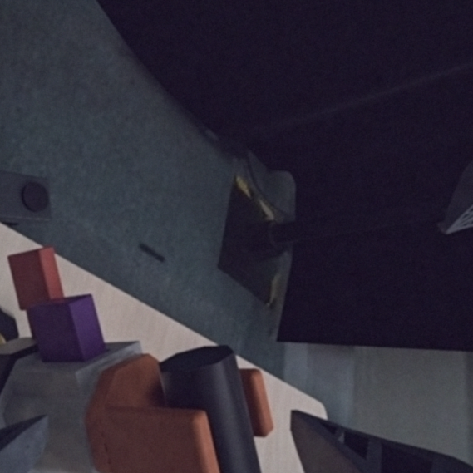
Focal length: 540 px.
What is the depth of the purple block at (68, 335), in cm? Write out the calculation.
Physical size ≈ 2.5 cm
Edge pixels: (59, 297), (75, 362)
Size in the image = √((75 − 59)² + (362 − 297)²) = 67 px
Depth = focal length × physical size / size in the image = 540 × 2.5 / 67 = 20.1 cm
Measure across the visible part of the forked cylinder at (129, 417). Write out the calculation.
Physical size ≈ 9.1 cm
Edge pixels: (9, 400), (265, 437)
Size in the image = √((265 − 9)² + (437 − 400)²) = 259 px
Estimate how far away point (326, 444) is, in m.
0.093
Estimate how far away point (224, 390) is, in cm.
15.5
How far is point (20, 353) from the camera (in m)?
0.203
